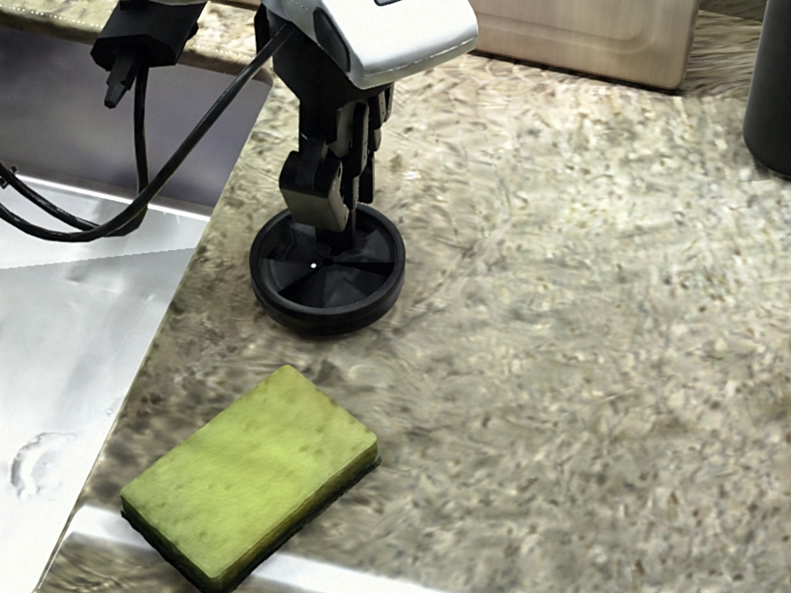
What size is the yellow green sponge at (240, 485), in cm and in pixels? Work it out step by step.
Real size ≈ 11.8 cm
Opposite edges: (160, 555), (335, 403)
Size in pixels = √((335 − 160)² + (555 − 403)²) = 232 px
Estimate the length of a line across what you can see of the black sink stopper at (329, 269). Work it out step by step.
Real size ≈ 8.5 cm
Opposite edges: (250, 276), (405, 264)
Size in pixels = √((405 − 250)² + (276 − 264)²) = 155 px
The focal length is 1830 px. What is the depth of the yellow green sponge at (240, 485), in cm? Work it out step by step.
Distance from the camera = focal length × real size ÷ size in pixels = 1830 × 11.8 ÷ 232 = 93.1 cm
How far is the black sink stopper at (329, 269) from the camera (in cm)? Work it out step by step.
Distance from the camera = focal length × real size ÷ size in pixels = 1830 × 8.5 ÷ 155 = 100.4 cm
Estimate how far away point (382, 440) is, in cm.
96.0
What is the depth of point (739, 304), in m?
1.025
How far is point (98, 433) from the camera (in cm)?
114.7
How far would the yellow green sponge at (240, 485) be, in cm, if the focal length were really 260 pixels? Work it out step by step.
Distance from the camera = focal length × real size ÷ size in pixels = 260 × 11.8 ÷ 232 = 13.2 cm
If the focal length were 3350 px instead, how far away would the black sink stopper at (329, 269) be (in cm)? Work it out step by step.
Distance from the camera = focal length × real size ÷ size in pixels = 3350 × 8.5 ÷ 155 = 183.7 cm
